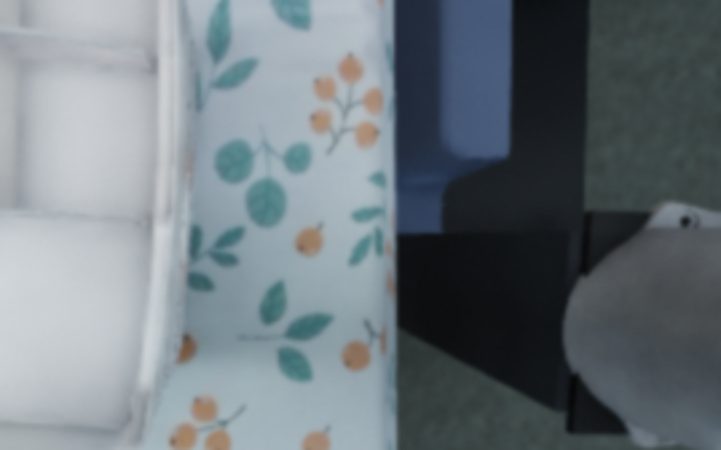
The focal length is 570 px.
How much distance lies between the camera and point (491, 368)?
22.55 inches

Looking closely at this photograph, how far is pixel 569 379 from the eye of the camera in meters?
0.470

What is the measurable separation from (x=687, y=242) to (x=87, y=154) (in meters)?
0.385

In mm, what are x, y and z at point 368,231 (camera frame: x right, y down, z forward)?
(0, 8, 433)

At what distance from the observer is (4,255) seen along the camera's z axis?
0.201 m

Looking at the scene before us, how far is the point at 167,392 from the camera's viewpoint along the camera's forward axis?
1.291ft

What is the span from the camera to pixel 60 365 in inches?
8.04

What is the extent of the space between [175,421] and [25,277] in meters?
0.231

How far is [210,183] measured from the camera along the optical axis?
0.406 m

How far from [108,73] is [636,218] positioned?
0.397 metres

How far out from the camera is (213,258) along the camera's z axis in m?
0.405

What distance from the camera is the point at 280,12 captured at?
0.421 meters

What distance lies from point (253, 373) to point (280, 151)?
165 mm

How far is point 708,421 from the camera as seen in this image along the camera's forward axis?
1.244 ft

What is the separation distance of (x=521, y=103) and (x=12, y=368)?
107.0cm

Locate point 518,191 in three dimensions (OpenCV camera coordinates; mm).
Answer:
(271, -50, 1149)

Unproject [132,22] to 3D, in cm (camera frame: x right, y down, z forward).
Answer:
(-8.9, -7.6, 21.6)
